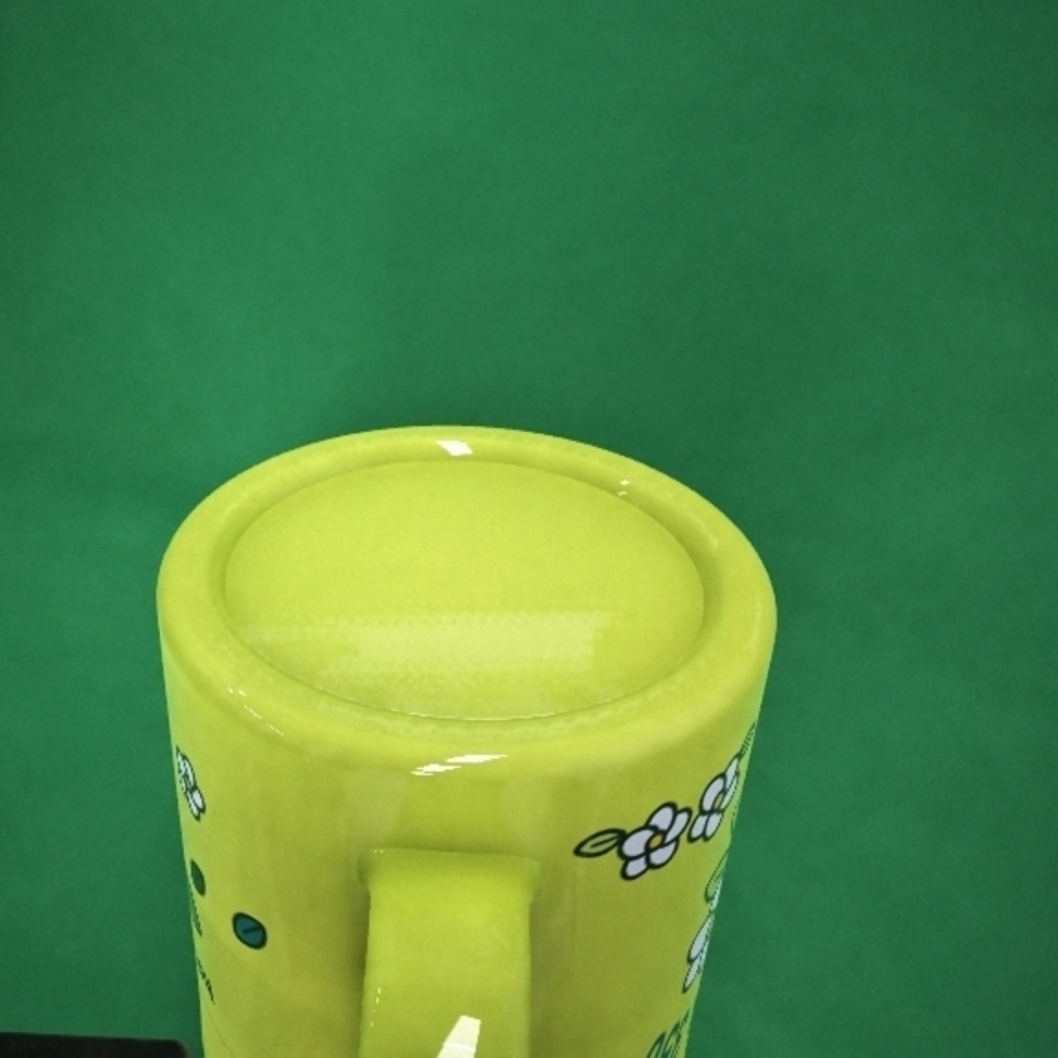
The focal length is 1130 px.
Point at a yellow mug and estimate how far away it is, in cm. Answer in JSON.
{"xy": [548, 777], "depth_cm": 12.2}
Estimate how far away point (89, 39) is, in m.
0.287
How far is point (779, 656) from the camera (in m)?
0.246
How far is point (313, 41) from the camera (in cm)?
28.2
